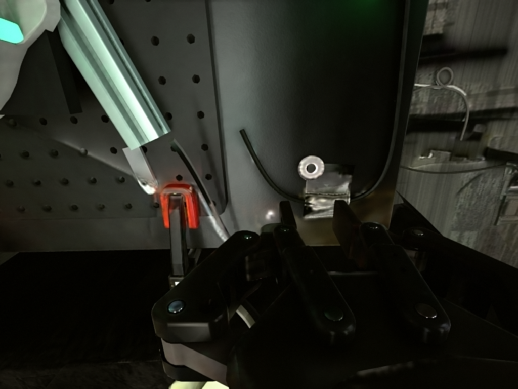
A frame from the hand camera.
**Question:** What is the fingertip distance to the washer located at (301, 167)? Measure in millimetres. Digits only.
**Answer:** 63

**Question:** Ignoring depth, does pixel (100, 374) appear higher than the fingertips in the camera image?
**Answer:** no

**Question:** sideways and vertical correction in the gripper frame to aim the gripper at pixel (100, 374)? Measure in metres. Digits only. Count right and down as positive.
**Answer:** -0.212, 0.217

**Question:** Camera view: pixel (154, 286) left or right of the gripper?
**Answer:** left

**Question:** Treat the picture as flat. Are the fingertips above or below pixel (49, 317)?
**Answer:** above

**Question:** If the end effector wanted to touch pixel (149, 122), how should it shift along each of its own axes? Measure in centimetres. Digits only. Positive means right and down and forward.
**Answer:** -11.0, -5.6, 2.6

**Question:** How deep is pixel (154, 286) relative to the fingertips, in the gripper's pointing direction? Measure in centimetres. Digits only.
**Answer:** 15.4

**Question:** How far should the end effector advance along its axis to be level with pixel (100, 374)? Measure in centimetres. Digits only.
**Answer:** 3.9

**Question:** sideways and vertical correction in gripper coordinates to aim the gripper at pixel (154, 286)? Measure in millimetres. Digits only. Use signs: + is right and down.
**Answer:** -194, 194

